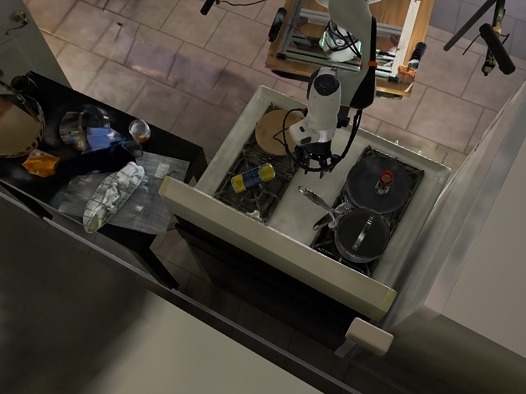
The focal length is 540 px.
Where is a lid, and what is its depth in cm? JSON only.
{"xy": [368, 238], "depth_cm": 167.0}
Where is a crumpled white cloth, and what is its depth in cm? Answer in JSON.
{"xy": [92, 222], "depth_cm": 206.2}
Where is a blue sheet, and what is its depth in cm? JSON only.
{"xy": [102, 140], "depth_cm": 220.8}
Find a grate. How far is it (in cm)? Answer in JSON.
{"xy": [274, 195], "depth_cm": 186.0}
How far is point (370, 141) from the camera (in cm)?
192.7
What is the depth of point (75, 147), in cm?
222.7
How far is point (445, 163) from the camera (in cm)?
282.1
